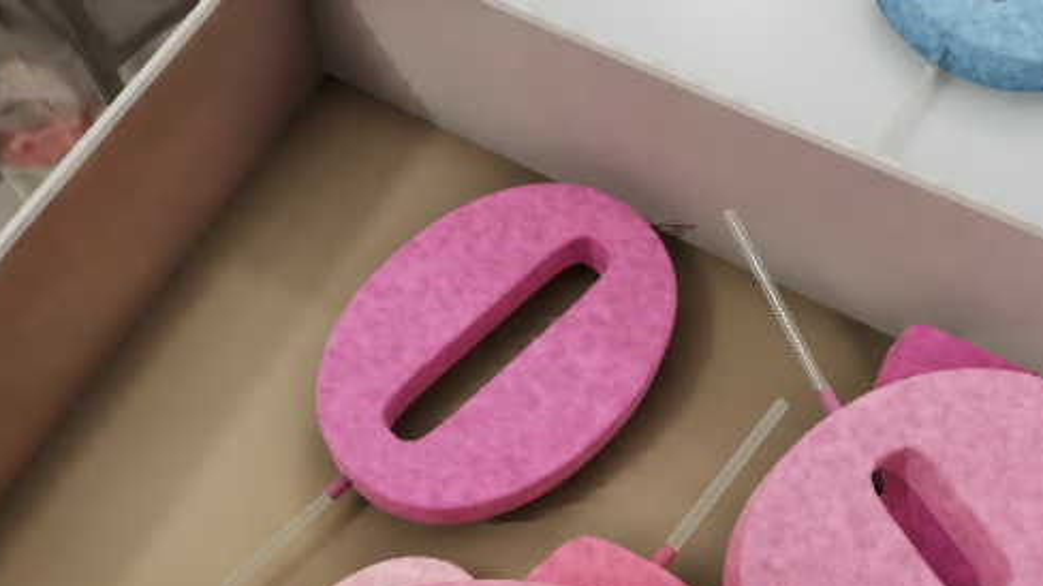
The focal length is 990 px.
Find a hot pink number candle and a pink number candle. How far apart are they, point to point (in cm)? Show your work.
Hot pink number candle: pixel (454, 276), depth ≈ 18.4 cm
Pink number candle: pixel (1033, 520), depth ≈ 14.4 cm
Gap in the image plane ≈ 9.5 cm
Depth gap = 18.4 − 14.4 = 4.0 cm
Total distance = √(gap in the image plane² + depth gap²) = √(9.5² + 4.0²) = 10.3 cm
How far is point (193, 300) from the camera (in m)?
0.19
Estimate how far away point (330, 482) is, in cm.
18.1
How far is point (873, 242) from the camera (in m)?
0.17
